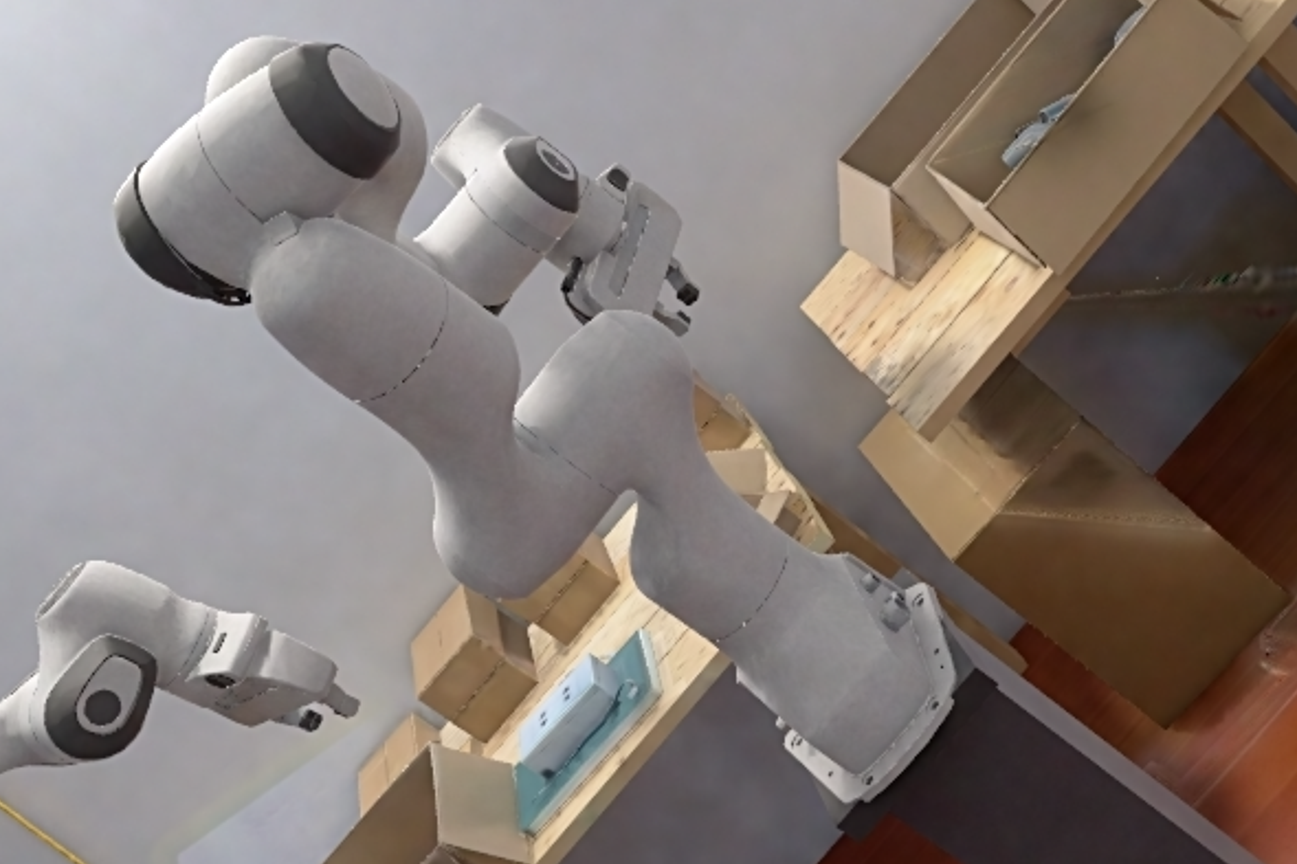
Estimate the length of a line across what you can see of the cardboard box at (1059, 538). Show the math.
Physical span ≈ 21.5 cm
Opposite edges: (1004, 602), (1131, 457)
Span in pixels = √((1131 − 1004)² + (602 − 457)²) = 193 px
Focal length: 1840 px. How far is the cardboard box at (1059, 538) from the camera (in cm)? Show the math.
Depth = focal length × physical span ÷ span in pixels = 1840 × 21.5 ÷ 193 = 205.0 cm
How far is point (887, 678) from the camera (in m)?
1.459
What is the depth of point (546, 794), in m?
1.925
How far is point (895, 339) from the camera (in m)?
2.007
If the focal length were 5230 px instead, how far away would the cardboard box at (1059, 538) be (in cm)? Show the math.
Depth = focal length × physical span ÷ span in pixels = 5230 × 21.5 ÷ 193 = 582.6 cm
